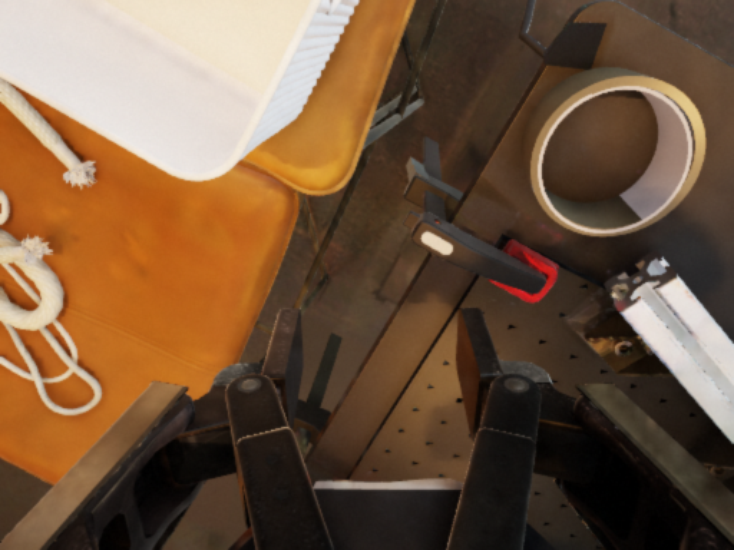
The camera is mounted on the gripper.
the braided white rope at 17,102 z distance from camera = 41.8 centimetres
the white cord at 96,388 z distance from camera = 57.0 centimetres
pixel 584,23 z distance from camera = 31.9 centimetres
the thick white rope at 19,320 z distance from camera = 53.3 centimetres
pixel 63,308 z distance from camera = 54.5 centimetres
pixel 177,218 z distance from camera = 45.8 centimetres
